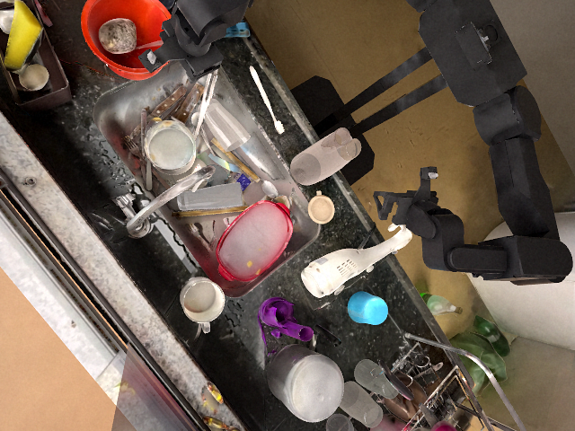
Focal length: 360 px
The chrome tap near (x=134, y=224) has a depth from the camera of 68.7 centimeters.
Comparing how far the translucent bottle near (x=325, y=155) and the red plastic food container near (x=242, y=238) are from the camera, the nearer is the translucent bottle.
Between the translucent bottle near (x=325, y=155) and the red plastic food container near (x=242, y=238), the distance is 30.6 centimeters.
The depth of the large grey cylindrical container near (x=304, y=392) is 78.8 centimeters.
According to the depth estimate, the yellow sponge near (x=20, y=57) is 68.1 centimeters from the camera.
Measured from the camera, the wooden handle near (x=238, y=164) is 101.6 centimeters away.
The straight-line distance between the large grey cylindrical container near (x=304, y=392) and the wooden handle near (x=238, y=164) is 60.4 centimeters.
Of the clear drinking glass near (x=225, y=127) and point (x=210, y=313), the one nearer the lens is point (x=210, y=313).
